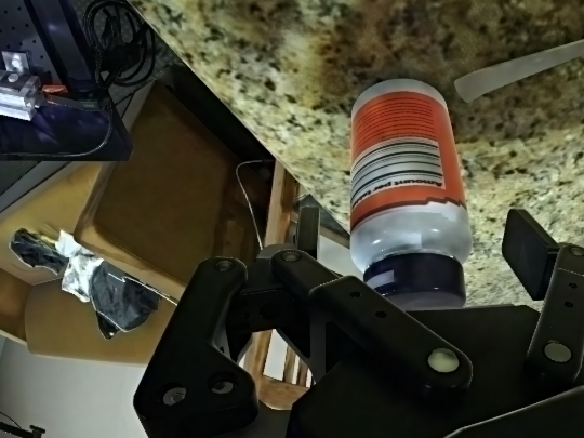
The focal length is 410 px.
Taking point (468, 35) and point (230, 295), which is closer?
point (230, 295)

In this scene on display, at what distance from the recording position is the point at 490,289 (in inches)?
15.37

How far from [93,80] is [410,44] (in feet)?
1.539

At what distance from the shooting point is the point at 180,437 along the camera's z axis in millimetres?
69

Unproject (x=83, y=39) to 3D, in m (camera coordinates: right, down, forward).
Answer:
(-0.274, -0.222, 0.453)

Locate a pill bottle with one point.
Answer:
(408,197)

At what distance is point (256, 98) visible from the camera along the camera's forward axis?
20.6 centimetres

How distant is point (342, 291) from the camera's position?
0.309 feet

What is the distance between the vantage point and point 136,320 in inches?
62.40

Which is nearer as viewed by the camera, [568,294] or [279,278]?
[568,294]

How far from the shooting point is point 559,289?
8.6cm

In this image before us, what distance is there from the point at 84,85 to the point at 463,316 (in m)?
0.560

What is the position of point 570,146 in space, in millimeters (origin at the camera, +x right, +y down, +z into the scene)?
(167, -42, 206)

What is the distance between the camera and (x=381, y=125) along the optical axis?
0.564 feet

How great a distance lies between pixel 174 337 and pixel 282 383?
2.720 ft

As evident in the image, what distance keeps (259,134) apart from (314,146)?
3.2 cm

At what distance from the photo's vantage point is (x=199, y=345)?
84 millimetres

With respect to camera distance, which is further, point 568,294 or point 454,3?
point 454,3
